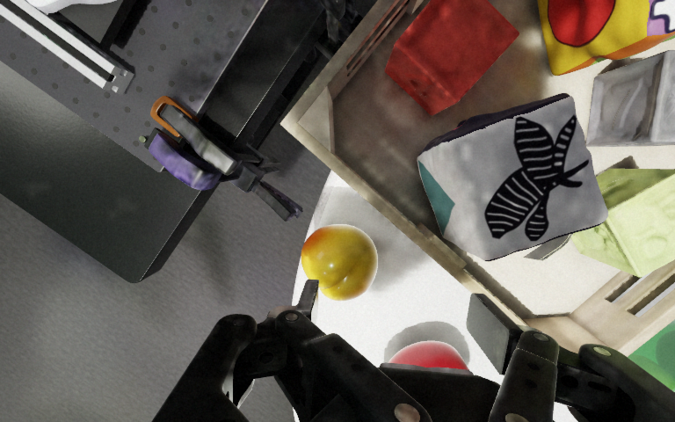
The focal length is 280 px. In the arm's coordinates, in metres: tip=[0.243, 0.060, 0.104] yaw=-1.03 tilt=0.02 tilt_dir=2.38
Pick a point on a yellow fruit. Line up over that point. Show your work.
Yellow fruit: at (323, 253)
Spot straight below the gripper: (377, 247)
Gap right in the image ≈ -0.044 m
Gap up in the image ≈ 0.009 m (as if seen from straight overhead; perspective puts the point's pixel below the landing spot)
Image right, in the arm's axes = (cos(yaw), sin(yaw)) = (cos(-1.03), sin(-1.03)) = (0.515, -0.857)
Image up, in the arm's axes = (-sin(yaw), cos(yaw)) = (0.857, 0.515)
Move = gap right * image right + gap up * image up = -0.044 * (0.515, -0.857) + 0.009 * (0.857, 0.515) = (-0.015, 0.042) m
New position = tip + move = (0.243, 0.060) + (-0.015, 0.042) = (0.228, 0.102) m
Length of the move = sqrt((-0.015)^2 + 0.042^2) = 0.045 m
Lined up already (within 0.02 m)? 0.045 >= 0.02, so no
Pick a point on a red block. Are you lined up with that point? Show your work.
Red block: at (453, 36)
Spot straight below the gripper: (377, 247)
Gap right in the image ≈ 0.026 m
Gap up in the image ≈ 0.156 m
Image right, in the arm's axes = (cos(yaw), sin(yaw)) = (cos(-1.03), sin(-1.03)) = (0.515, -0.857)
Image up, in the arm's axes = (-sin(yaw), cos(yaw)) = (0.857, 0.515)
Move = gap right * image right + gap up * image up = 0.026 * (0.515, -0.857) + 0.156 * (0.857, 0.515) = (0.147, 0.058) m
New position = tip + move = (0.243, 0.060) + (0.147, 0.058) = (0.390, 0.118) m
Length of the move = sqrt(0.147^2 + 0.058^2) = 0.158 m
Lined up (within 0.02 m)? 0.158 >= 0.02, so no
